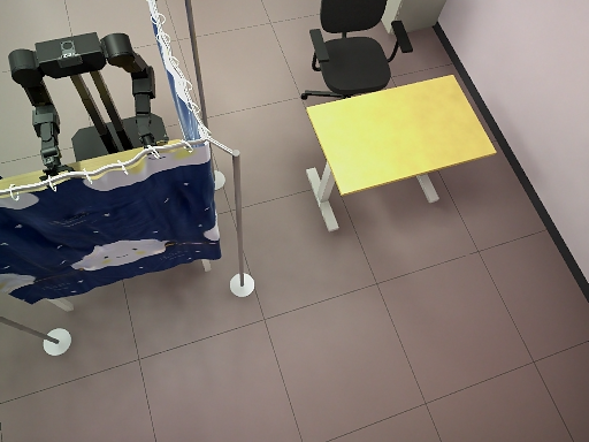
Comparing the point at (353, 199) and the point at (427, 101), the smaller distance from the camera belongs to the point at (427, 101).
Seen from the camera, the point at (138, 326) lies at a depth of 292 centimeters.
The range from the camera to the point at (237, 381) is 284 centimeters.
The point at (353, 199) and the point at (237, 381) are 149 centimeters apart.
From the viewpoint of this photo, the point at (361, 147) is 270 centimeters away.
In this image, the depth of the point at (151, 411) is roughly 274 centimeters.
